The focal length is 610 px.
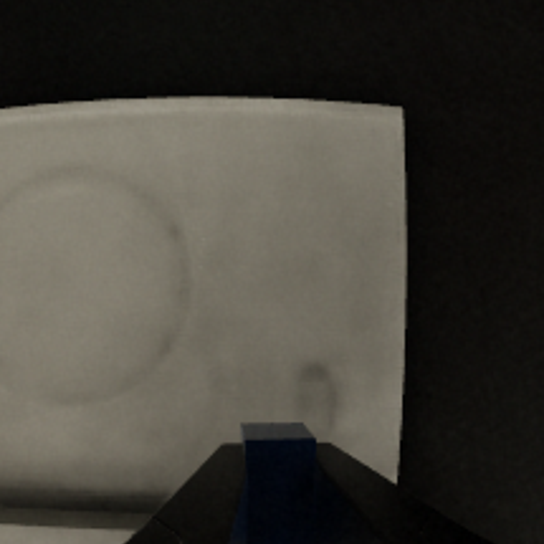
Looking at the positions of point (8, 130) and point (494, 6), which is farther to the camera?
point (494, 6)

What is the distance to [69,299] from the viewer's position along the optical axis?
0.154 metres

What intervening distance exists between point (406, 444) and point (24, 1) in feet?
0.568

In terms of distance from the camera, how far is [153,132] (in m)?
0.159

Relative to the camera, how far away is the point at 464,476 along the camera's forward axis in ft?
0.542

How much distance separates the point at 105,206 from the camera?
0.157 metres

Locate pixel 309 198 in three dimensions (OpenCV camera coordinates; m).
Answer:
(0.010, -0.019, 0.161)

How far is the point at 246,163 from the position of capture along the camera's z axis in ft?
0.527

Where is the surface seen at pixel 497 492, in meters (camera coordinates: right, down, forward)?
(0.069, 0.062, 0.166)

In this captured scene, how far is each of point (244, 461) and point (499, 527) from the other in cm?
11.2

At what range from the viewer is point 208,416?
0.507 feet

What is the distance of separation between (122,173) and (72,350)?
4.9 centimetres

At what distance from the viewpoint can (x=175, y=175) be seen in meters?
0.159

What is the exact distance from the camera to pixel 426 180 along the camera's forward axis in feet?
0.560

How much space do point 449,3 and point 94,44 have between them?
4.19 inches
